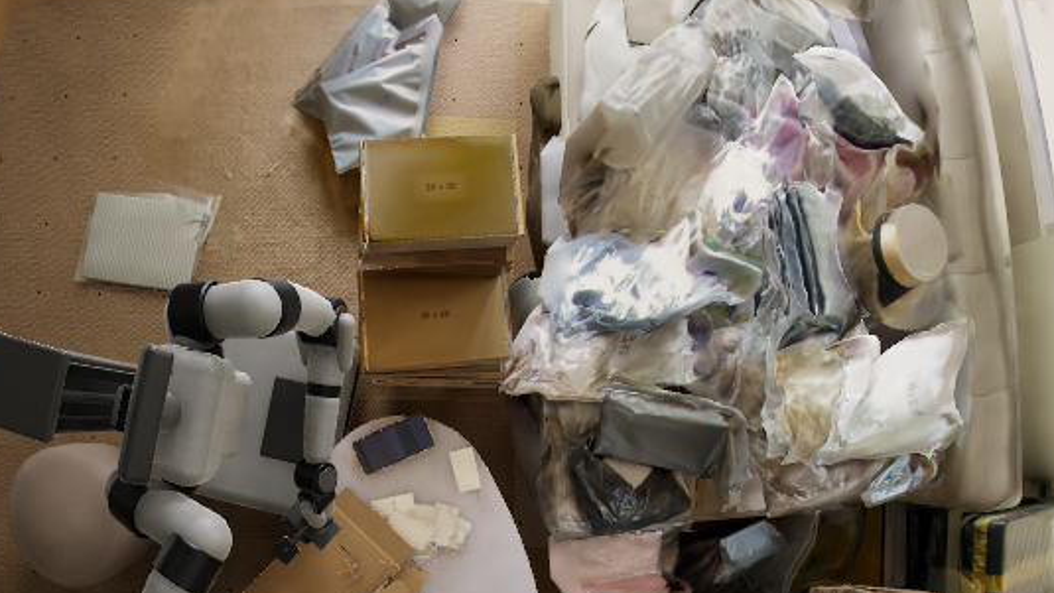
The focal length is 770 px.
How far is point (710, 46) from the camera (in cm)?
176.8
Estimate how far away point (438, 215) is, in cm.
141.2
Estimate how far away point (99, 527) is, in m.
1.549
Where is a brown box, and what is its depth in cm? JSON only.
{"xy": [479, 188], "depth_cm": 143.5}
